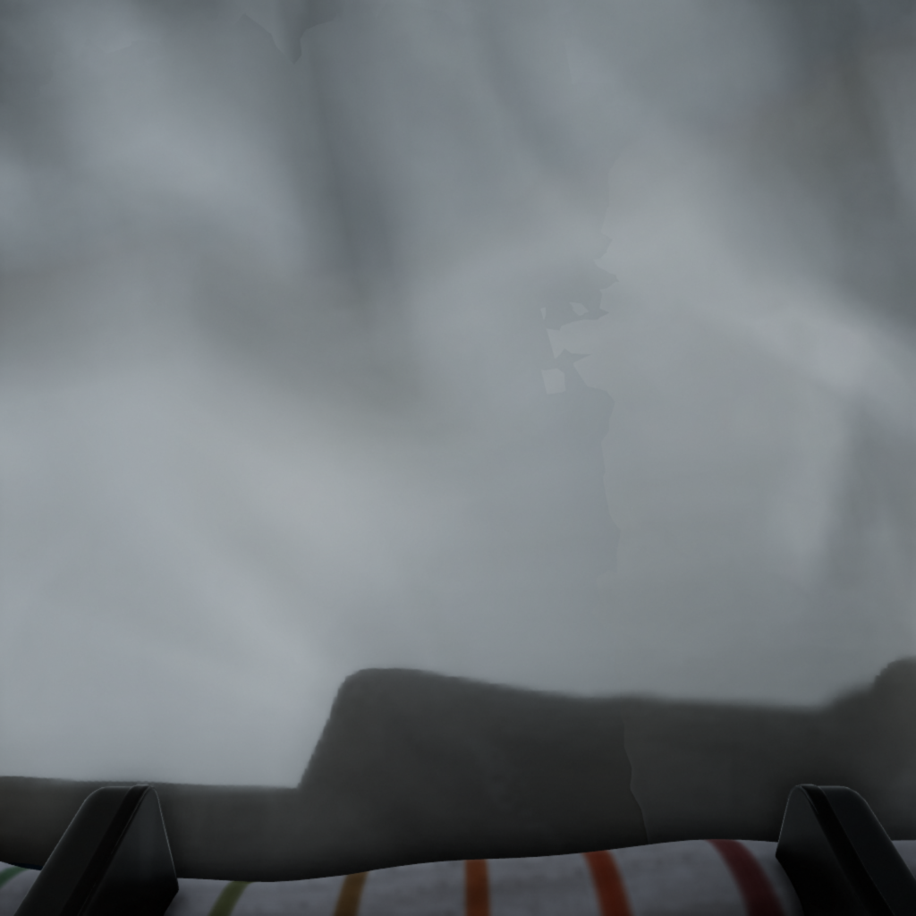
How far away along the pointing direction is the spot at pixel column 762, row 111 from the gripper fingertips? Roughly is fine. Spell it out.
Five centimetres.
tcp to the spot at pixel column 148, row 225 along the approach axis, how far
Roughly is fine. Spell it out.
Six centimetres.
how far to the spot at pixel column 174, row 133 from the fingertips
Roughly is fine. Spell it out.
Eleven centimetres.
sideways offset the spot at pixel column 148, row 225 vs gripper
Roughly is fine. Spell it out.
Left: six centimetres.
